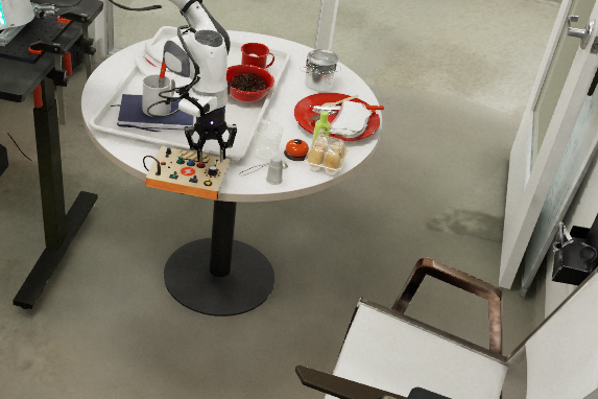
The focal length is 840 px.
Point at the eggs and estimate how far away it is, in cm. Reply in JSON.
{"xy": [329, 158], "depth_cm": 227.5}
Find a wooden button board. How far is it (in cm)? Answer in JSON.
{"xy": [191, 172], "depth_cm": 222.3}
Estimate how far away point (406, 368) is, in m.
2.26
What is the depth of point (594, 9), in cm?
255.0
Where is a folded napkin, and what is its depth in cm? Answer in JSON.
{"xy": [352, 126], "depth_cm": 242.9}
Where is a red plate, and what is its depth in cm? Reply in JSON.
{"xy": [302, 112], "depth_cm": 251.6}
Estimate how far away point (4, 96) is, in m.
2.24
